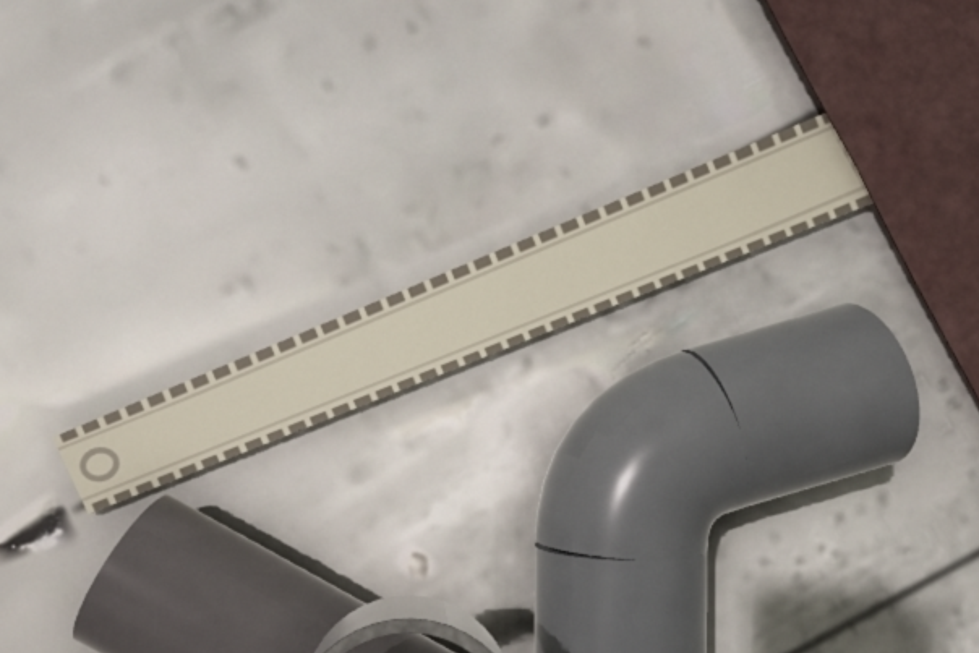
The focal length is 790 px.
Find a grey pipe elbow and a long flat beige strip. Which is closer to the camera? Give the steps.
Grey pipe elbow: at (688, 469), depth ≈ 12.4 cm
Long flat beige strip: at (615, 248), depth ≈ 15.1 cm
Comparison: 12.4 < 15.1
Closer: grey pipe elbow
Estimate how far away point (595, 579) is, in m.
0.126
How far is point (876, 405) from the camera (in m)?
0.124
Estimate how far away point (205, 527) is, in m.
0.135
